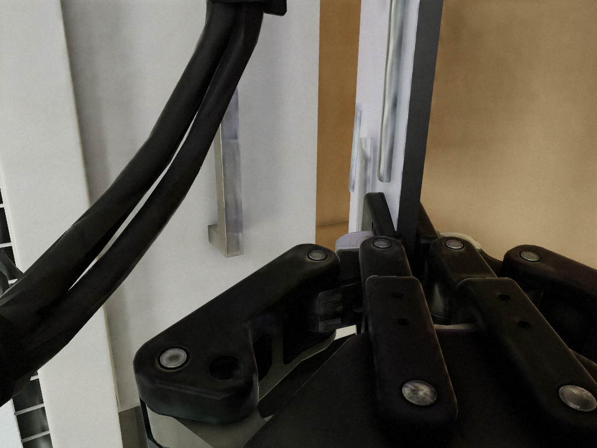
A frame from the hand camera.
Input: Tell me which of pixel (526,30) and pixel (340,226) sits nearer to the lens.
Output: pixel (526,30)
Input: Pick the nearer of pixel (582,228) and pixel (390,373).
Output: pixel (390,373)
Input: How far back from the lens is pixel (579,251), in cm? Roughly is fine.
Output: 37cm
